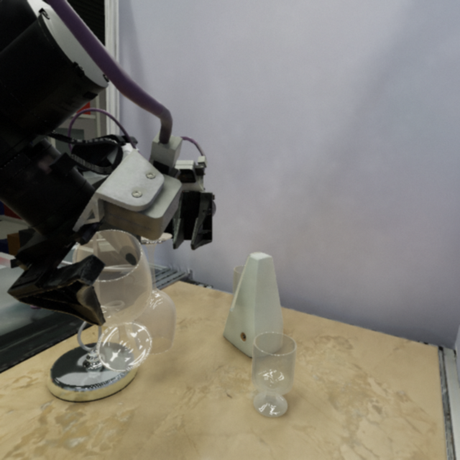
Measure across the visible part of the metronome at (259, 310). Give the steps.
True span ≈ 17.6 cm
Opposite edges: (243, 353), (274, 272)
Apparent span = √((274 − 243)² + (353 − 272)²) = 87 px
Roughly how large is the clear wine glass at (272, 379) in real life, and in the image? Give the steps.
True span ≈ 12.8 cm
Opposite edges: (269, 416), (276, 332)
Apparent span = √((276 − 269)² + (416 − 332)²) = 84 px
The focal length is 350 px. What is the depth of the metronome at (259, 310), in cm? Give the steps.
Depth = focal length × true span / apparent span = 350 × 17.6 / 87 = 70.8 cm
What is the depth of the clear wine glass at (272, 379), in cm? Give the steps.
Depth = focal length × true span / apparent span = 350 × 12.8 / 84 = 53.3 cm
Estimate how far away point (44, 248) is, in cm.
27.2
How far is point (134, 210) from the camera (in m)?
0.220
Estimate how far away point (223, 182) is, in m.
1.026
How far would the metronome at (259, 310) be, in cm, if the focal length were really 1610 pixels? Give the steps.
Depth = focal length × true span / apparent span = 1610 × 17.6 / 87 = 325.7 cm
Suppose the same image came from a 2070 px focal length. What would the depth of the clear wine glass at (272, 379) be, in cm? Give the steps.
Depth = focal length × true span / apparent span = 2070 × 12.8 / 84 = 315.4 cm
